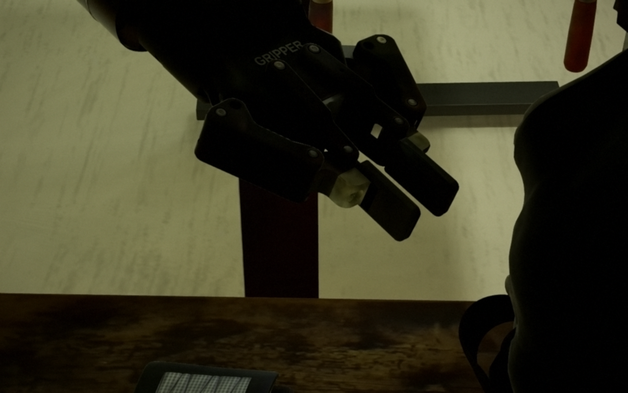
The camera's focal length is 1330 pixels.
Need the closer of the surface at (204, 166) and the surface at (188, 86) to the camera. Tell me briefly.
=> the surface at (188, 86)
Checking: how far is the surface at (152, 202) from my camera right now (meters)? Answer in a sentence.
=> The surface at (152, 202) sits about 2.27 meters away.
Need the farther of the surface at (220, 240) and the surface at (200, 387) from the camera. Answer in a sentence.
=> The surface at (220, 240) is deeper.
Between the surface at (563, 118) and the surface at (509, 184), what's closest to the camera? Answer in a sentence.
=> The surface at (563, 118) is nearer the lens.
